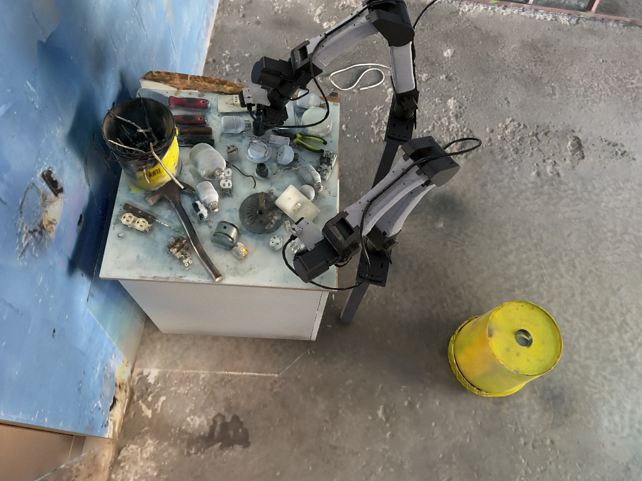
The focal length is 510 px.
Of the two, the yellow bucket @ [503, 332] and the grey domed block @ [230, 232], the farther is the yellow bucket.
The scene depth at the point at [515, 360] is 1.69 metres.
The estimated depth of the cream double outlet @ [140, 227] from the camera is 1.35 metres.
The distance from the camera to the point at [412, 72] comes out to 1.38 metres.
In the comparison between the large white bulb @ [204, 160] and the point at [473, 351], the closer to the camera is the large white bulb @ [204, 160].
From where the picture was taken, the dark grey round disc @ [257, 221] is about 1.40 metres away.
